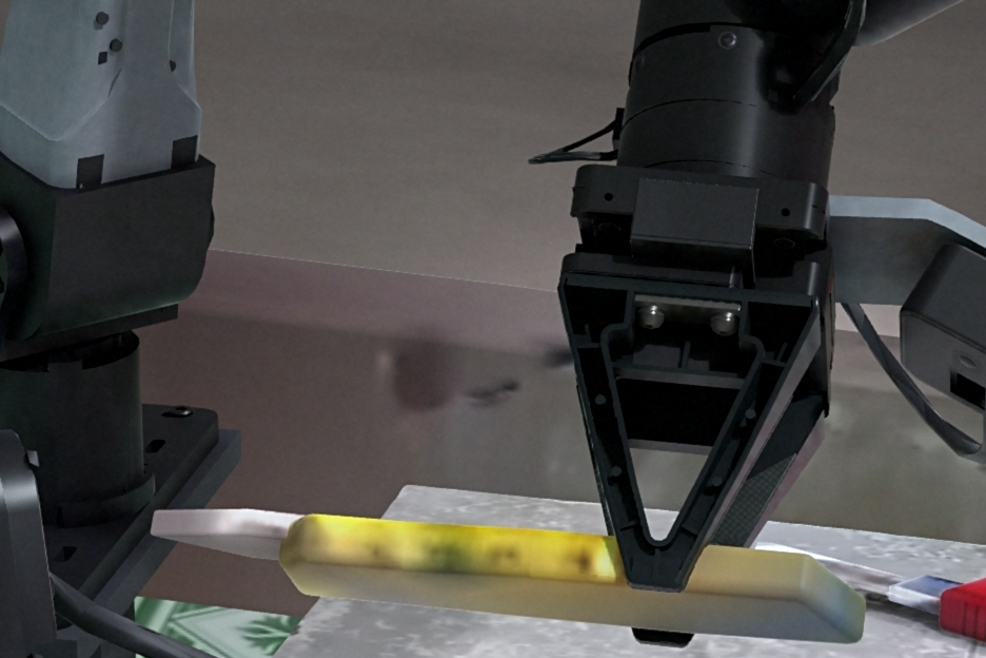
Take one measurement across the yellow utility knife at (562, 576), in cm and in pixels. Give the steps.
Physical size: about 16.9 cm
Edge pixels: (218, 549), (865, 601)
Apparent size = sqrt((865 - 218)^2 + (601 - 549)^2) = 649 px
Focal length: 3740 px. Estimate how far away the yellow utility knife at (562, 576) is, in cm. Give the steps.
Distance = focal length * physical size / apparent size = 3740 * 16.9 / 649 = 97.4 cm
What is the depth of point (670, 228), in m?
0.942
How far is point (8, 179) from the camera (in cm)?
128.2
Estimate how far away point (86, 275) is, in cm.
128.6
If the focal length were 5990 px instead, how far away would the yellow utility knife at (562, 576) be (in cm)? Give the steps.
Distance = focal length * physical size / apparent size = 5990 * 16.9 / 649 = 156.0 cm
